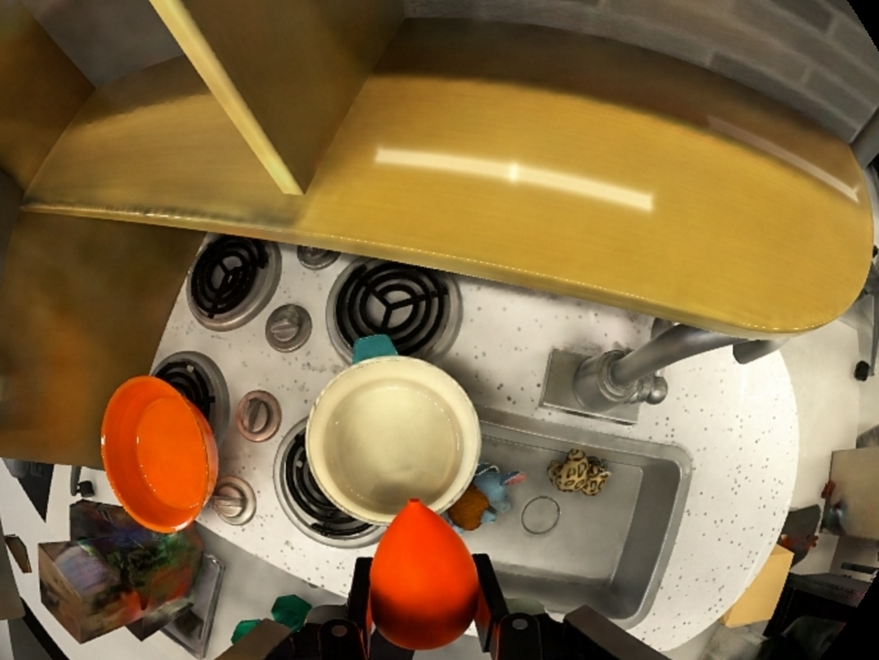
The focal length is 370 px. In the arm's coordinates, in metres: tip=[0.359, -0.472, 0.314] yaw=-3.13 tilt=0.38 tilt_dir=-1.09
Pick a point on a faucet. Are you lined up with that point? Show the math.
Faucet: pixel (595, 392)
Where the gripper would land: (450, 494)
Offset right in the image ≈ 0.115 m
Offset up in the image ≈ 0.082 m
Image right, in the arm's axes = (cos(yaw), sin(yaw)) = (cos(-3.13), sin(-3.13)) = (-1.000, -0.012)
Image up, in the arm's axes = (-sin(yaw), cos(yaw)) = (0.012, -1.000)
Move = offset right × image right + offset up × image up = 0.115 × (-1.000, -0.012) + 0.082 × (0.012, -1.000) = (-0.114, -0.083) m
Target = tip + move = (0.359, -0.472) + (-0.114, -0.083) = (0.245, -0.555) m
Length of the move = √((-0.114)² + (-0.083)²) = 0.141 m
Lined up (within 0.02 m)? 0.141 ≥ 0.02, so no
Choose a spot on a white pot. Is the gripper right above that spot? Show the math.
White pot: pixel (376, 420)
Where the gripper would land: (450, 494)
Offset right in the image ≈ -0.059 m
Offset up in the image ≈ 0.073 m
Image right, in the arm's axes = (cos(yaw), sin(yaw)) = (cos(-3.13), sin(-3.13)) = (-1.000, -0.012)
Image up, in the arm's axes = (-sin(yaw), cos(yaw)) = (0.012, -1.000)
Move = offset right × image right + offset up × image up = -0.059 × (-1.000, -0.012) + 0.073 × (0.012, -1.000) = (0.060, -0.072) m
Target = tip + move = (0.359, -0.472) + (0.060, -0.072) = (0.419, -0.544) m
Length of the move = √(0.060² + (-0.072)²) = 0.094 m
Lined up (within 0.02 m)? 0.094 ≥ 0.02, so no
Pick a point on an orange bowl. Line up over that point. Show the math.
Orange bowl: pixel (153, 438)
Where the gripper would land: (450, 494)
Offset right in the image ≈ -0.317 m
Offset up in the image ≈ 0.037 m
Image right, in the arm's axes = (cos(yaw), sin(yaw)) = (cos(-3.13), sin(-3.13)) = (-1.000, -0.012)
Image up, in the arm's axes = (-sin(yaw), cos(yaw)) = (0.012, -1.000)
Move = offset right × image right + offset up × image up = -0.317 × (-1.000, -0.012) + 0.037 × (0.012, -1.000) = (0.317, -0.033) m
Target = tip + move = (0.359, -0.472) + (0.317, -0.033) = (0.676, -0.505) m
Length of the move = √(0.317² + (-0.033)²) = 0.319 m
Lined up to begin with (within 0.02 m)? 0.319 ≥ 0.02, so no
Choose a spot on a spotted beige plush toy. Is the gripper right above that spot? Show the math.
Spotted beige plush toy: pixel (590, 479)
Where the gripper would land: (450, 494)
Offset right in the image ≈ 0.139 m
Offset up in the image ≈ 0.005 m
Image right, in the arm's axes = (cos(yaw), sin(yaw)) = (cos(-3.13), sin(-3.13)) = (-1.000, -0.012)
Image up, in the arm's axes = (-sin(yaw), cos(yaw)) = (0.012, -1.000)
Move = offset right × image right + offset up × image up = 0.139 × (-1.000, -0.012) + 0.005 × (0.012, -1.000) = (-0.139, -0.007) m
Target = tip + move = (0.359, -0.472) + (-0.139, -0.007) = (0.220, -0.479) m
Length of the move = √((-0.139)² + (-0.007)²) = 0.139 m
Lined up (within 0.02 m)? 0.139 ≥ 0.02, so no
